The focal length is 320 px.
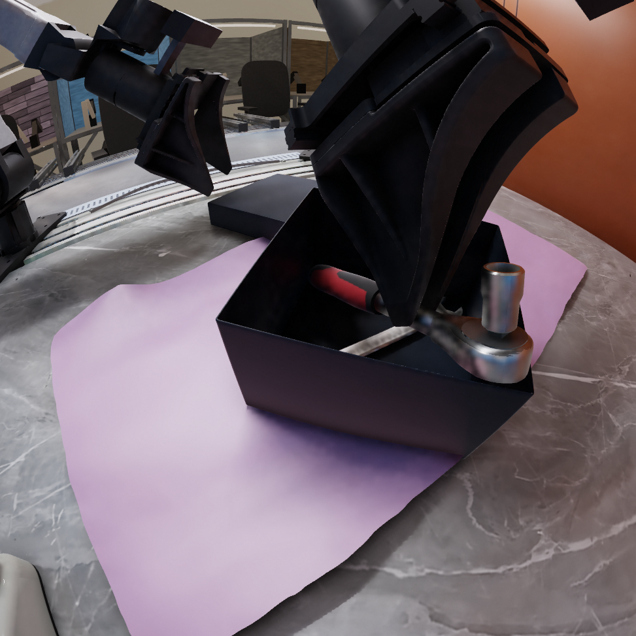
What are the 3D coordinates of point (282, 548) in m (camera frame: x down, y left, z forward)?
(0.095, 0.015, 0.109)

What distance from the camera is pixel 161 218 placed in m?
0.366

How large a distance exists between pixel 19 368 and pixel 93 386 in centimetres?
9.2

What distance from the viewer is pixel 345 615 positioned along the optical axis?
0.312 ft

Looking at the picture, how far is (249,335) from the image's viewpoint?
0.396ft

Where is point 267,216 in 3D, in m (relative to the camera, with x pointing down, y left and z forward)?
(-0.098, 0.049, 0.297)

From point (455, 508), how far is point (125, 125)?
2.030 meters

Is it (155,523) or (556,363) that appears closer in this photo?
(155,523)

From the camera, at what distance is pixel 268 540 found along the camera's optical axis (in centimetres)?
11.2

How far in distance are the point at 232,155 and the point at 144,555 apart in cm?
70.9

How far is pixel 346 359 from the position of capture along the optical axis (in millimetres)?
113

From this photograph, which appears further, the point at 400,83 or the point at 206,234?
the point at 206,234

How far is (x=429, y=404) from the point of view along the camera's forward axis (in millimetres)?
119

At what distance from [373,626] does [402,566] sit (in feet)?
0.106

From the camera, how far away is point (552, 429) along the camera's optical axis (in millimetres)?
161

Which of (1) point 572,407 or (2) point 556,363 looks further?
(2) point 556,363

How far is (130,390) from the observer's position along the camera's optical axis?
175 millimetres
